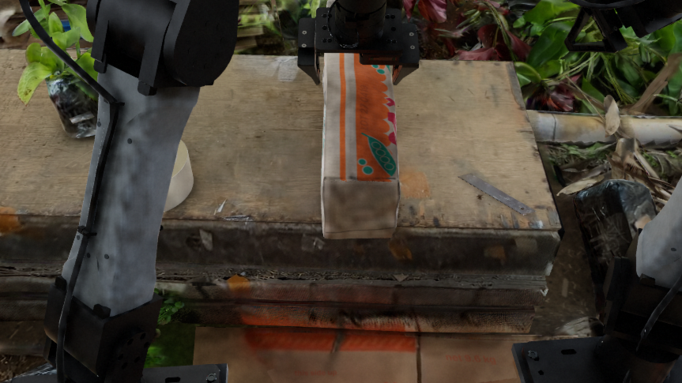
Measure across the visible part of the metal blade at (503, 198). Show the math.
Actual size ≈ 9.9 cm
Endpoints: (463, 175), (529, 213)
Apparent size = √((529 - 463)² + (213 - 175)²) = 76 px
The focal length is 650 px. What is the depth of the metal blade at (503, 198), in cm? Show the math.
Depth = focal length · actual size / apparent size = 650 · 9.9 / 76 = 84.7 cm
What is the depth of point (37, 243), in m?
0.834
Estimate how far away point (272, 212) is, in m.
0.809
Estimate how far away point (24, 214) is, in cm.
80.4
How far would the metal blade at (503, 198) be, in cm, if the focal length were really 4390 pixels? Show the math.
Depth = focal length · actual size / apparent size = 4390 · 9.9 / 76 = 571.9 cm
